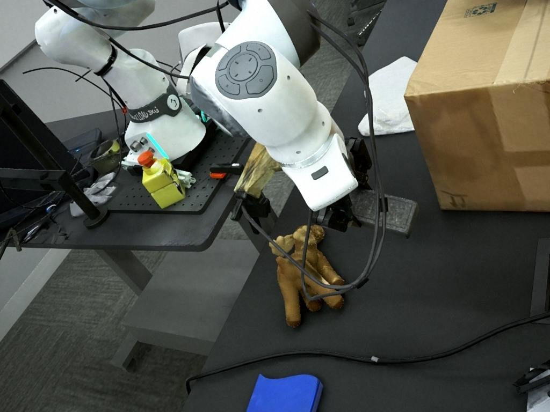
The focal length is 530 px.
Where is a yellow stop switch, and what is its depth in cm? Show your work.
Position in the image: (154, 177)
Opposite edges: (142, 153), (177, 201)
Span in the image = √((177 - 142)² + (201 - 153)²) = 59 px
Real span ≈ 12.8 cm
Distance = focal length · real span / span in the image = 530 · 12.8 / 59 = 115.0 cm
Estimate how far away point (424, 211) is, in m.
1.01
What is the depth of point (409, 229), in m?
0.77
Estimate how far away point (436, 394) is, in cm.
74.6
